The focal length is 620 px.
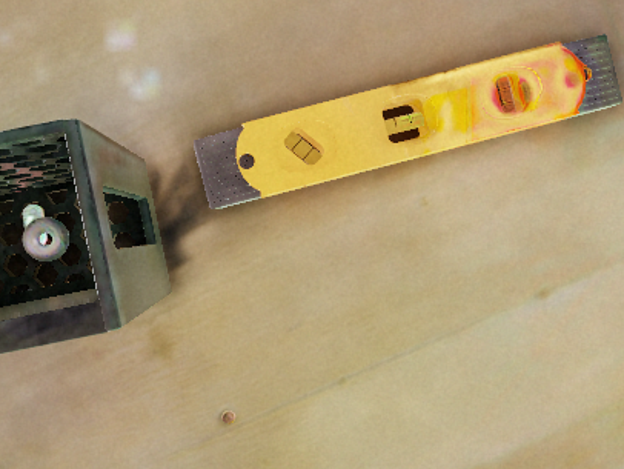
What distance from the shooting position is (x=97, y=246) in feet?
0.711

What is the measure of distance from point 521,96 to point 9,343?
0.932 feet

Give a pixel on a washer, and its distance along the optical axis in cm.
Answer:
[43, 252], 33.3 cm

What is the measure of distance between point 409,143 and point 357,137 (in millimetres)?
29

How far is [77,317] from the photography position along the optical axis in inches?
8.50

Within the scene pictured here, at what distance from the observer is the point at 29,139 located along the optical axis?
214 mm

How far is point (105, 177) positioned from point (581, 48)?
0.266 metres

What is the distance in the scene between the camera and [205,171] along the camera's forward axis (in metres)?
0.337

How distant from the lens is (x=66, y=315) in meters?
0.216

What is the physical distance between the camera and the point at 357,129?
338mm

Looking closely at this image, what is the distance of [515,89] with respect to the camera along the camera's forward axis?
0.354 meters

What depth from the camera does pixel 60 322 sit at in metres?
0.215

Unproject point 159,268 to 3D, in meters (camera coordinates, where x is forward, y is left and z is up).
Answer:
(0.321, 0.081, -0.018)

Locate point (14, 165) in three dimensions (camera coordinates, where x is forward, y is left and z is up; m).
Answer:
(0.261, 0.130, 0.030)

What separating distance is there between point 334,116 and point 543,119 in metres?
0.114
